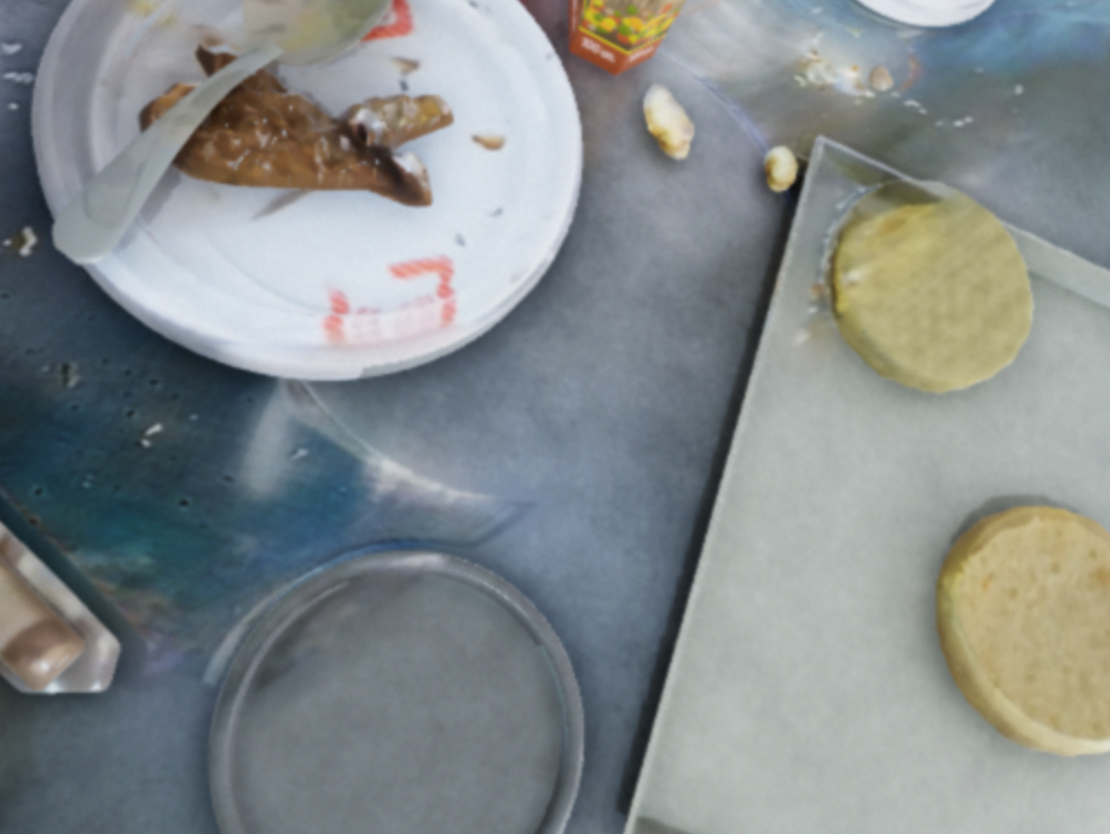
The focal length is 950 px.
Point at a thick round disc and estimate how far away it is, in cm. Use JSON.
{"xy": [936, 262], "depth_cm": 34.8}
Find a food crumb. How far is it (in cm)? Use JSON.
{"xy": [662, 118], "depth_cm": 34.5}
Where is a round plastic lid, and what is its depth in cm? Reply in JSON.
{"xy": [456, 682], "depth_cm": 28.0}
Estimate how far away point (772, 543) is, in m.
0.318
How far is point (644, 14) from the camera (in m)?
0.323
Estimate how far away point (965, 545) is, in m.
0.326
